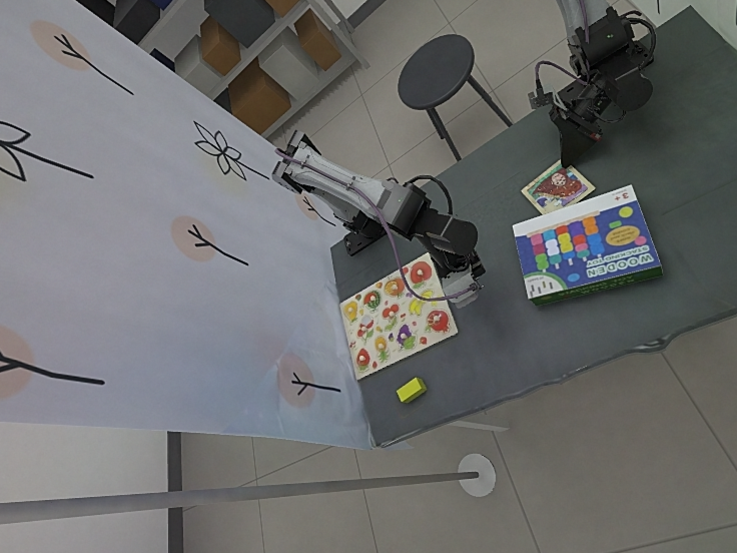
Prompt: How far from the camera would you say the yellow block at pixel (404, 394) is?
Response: 97.6 centimeters

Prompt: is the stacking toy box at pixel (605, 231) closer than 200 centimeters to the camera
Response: Yes

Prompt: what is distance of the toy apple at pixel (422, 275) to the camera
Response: 107.2 centimeters

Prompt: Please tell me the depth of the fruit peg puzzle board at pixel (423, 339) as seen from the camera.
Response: 101.7 centimeters

